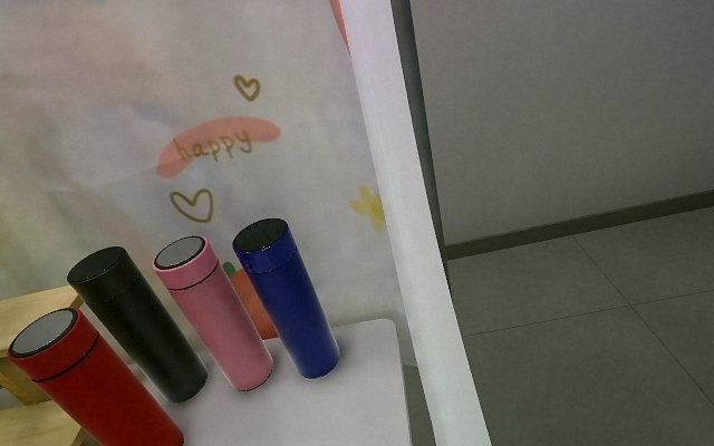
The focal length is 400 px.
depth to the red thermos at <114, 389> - 40.9cm.
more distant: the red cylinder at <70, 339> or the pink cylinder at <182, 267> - The pink cylinder.
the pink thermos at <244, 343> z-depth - 50.6cm.
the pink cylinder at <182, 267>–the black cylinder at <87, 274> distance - 10.9cm.
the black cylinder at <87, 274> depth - 43.8cm.
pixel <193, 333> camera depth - 65.4cm.
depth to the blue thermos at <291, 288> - 44.9cm.
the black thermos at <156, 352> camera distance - 50.1cm.
